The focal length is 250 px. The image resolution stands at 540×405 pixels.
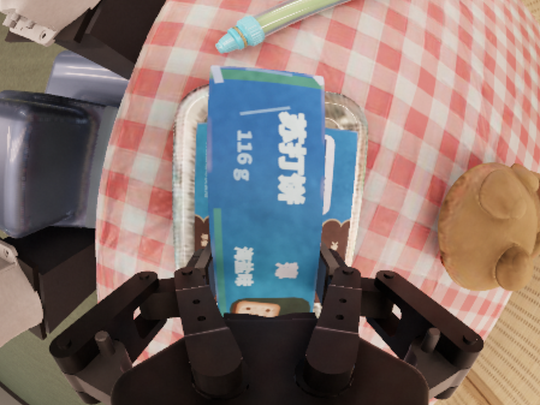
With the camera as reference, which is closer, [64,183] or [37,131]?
[37,131]

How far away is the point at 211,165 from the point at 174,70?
7.31 inches

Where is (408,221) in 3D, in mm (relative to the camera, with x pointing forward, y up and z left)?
(269, -22, -168)

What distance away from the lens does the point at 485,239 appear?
173 millimetres

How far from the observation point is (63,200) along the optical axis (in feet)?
1.077

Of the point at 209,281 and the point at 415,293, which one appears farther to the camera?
the point at 209,281

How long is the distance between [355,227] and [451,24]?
33.0cm

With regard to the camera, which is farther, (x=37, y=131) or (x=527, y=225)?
(x=37, y=131)

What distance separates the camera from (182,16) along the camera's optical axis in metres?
0.213

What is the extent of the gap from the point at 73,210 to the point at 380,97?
52.6cm

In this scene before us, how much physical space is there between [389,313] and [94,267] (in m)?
0.570

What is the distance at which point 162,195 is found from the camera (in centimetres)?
25.0

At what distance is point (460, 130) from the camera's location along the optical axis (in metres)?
0.251

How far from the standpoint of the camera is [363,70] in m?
0.235

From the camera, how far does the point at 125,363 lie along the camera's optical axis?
0.057 metres

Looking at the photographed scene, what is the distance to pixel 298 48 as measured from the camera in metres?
0.228

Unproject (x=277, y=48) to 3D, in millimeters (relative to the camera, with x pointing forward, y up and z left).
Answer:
(227, 162, -9)
